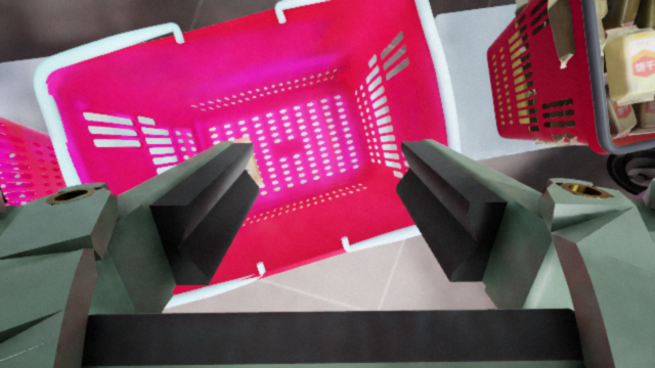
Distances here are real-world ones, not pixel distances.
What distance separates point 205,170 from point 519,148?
0.585 meters

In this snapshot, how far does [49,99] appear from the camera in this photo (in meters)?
0.220

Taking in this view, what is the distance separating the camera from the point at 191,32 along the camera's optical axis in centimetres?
22.3

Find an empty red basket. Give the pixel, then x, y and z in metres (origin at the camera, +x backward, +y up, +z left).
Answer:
(115,63), at (-0.232, 0.113, 0.199)

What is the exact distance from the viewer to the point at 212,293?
0.254 meters

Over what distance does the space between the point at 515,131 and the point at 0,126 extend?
2.636 feet

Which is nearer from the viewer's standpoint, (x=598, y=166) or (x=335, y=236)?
(x=335, y=236)

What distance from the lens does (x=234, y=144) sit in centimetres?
9.2

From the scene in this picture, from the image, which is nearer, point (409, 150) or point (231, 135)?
point (409, 150)

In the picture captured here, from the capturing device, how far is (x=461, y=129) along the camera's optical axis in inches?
18.56

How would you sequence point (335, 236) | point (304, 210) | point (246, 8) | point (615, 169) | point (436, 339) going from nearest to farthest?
1. point (436, 339)
2. point (335, 236)
3. point (304, 210)
4. point (246, 8)
5. point (615, 169)

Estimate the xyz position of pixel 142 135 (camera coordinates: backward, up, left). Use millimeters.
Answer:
(-310, 61, 231)

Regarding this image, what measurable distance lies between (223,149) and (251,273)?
213mm

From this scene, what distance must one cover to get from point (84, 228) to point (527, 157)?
77.2 centimetres

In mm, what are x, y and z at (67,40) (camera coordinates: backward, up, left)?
(-510, 296, 536)

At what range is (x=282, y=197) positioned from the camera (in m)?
0.452

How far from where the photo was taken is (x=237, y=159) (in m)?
0.078

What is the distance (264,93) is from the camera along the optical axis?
1.302 feet
